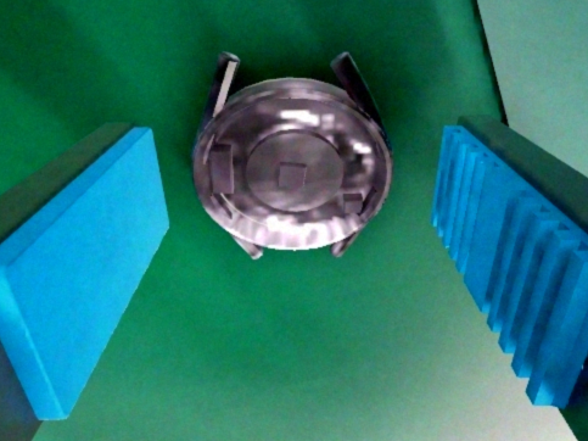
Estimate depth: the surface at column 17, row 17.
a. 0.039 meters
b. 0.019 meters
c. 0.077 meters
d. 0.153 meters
c
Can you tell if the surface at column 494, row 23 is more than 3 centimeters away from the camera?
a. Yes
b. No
a
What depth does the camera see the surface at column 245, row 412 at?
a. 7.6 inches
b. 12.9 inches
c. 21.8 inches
a
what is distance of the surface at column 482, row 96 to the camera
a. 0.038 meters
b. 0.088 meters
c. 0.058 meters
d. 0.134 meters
b
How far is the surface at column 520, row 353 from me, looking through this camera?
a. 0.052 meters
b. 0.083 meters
a
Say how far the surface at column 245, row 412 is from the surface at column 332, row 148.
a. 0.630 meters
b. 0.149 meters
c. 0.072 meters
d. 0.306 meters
b
